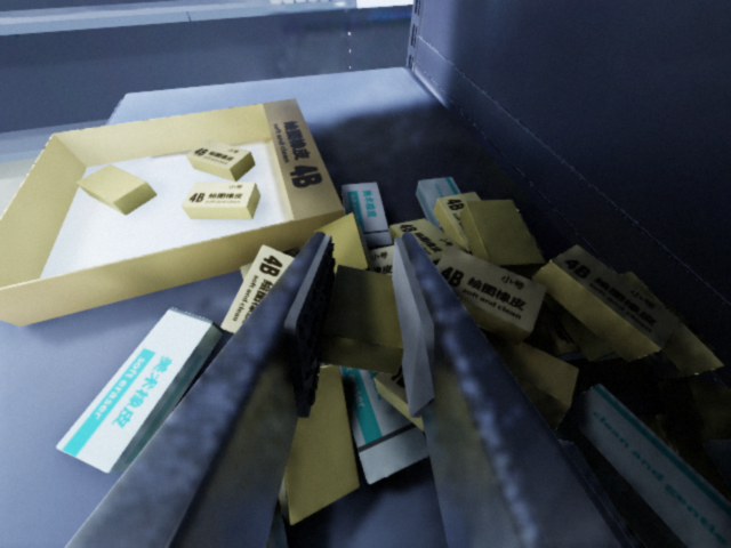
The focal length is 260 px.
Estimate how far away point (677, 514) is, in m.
0.062
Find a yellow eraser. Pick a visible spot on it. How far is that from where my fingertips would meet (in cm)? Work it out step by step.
Where the fingertips would meet: pixel (363, 267), depth: about 9.3 cm
Yellow eraser: pixel (360, 324), depth: about 6.8 cm
Forward = object depth - fingertip depth = 6.8 - 9.3 = -2.5 cm
Right of the fingertips: about -0.1 cm
Down from the fingertips: about 1.6 cm
Straight-line distance = sqrt(forward^2 + right^2 + down^2) = sqrt((-2.5)^2 + (-0.1)^2 + 1.6^2) = 3.0 cm
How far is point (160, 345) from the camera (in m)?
0.101
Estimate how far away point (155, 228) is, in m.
0.148
